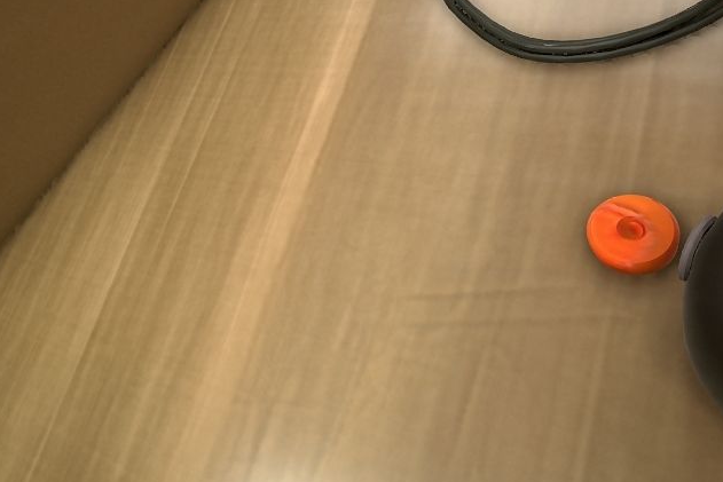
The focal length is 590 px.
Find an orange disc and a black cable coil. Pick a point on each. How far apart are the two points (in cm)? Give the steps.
Orange disc: at (617, 238), depth ≈ 27.9 cm
Black cable coil: at (566, 53), depth ≈ 33.9 cm
Gap across the image ≈ 10.4 cm
Depth gap = 33.9 - 27.9 = 6.0 cm
Total distance = sqrt(gap across the image^2 + depth gap^2) = sqrt(10.4^2 + 6.0^2) = 12.0 cm
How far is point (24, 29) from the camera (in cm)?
44.7
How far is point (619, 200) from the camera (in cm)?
28.6
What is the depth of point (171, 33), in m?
0.54
